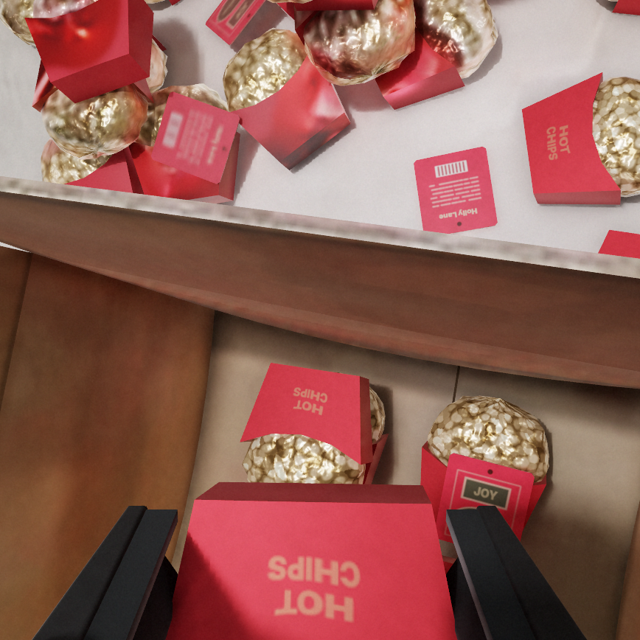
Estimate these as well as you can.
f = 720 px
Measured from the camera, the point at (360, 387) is 422 millimetres away.
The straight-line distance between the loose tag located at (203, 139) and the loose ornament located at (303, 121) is 73 millimetres.
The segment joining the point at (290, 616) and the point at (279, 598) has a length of 5 millimetres.
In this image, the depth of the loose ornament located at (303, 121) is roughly 495 millimetres.
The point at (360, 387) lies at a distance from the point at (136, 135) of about 242 millimetres.
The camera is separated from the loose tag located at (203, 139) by 506 millimetres.
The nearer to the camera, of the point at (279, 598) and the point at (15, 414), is the point at (279, 598).
